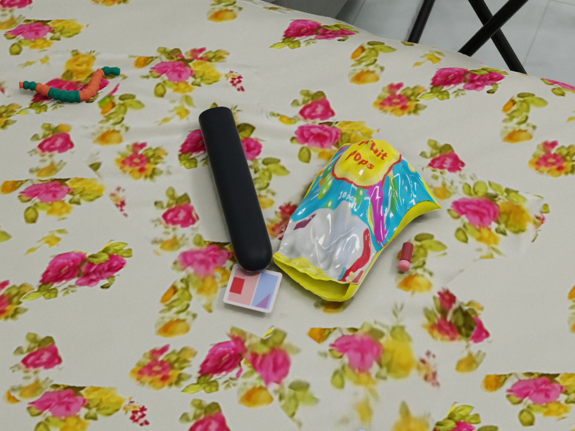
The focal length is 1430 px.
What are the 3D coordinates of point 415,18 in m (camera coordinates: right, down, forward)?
(0.222, -0.341, 2.473)

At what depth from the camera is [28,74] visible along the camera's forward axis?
6.016 ft

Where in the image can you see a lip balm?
(405, 258)

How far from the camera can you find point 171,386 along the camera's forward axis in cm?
154.2

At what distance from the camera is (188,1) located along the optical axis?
1905mm

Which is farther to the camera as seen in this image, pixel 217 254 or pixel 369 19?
pixel 369 19

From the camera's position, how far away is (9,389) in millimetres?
1537

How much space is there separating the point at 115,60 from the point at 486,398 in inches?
26.07

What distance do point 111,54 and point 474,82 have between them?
47.0cm

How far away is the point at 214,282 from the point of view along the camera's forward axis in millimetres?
1631

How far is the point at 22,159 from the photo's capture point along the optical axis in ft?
5.713

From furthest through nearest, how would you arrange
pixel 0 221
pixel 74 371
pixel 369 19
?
pixel 369 19, pixel 0 221, pixel 74 371

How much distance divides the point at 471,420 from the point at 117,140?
0.559 m

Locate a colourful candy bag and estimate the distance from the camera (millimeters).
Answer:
(330, 237), 1649 millimeters

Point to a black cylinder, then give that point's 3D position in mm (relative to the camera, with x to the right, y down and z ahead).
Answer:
(235,210), at (-60, -6, 1648)

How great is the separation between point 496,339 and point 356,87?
0.396m

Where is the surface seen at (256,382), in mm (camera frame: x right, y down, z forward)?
(-33, 181, 1548)

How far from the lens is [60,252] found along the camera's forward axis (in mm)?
1649

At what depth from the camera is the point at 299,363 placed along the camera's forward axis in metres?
1.565

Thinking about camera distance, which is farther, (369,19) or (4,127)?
(369,19)
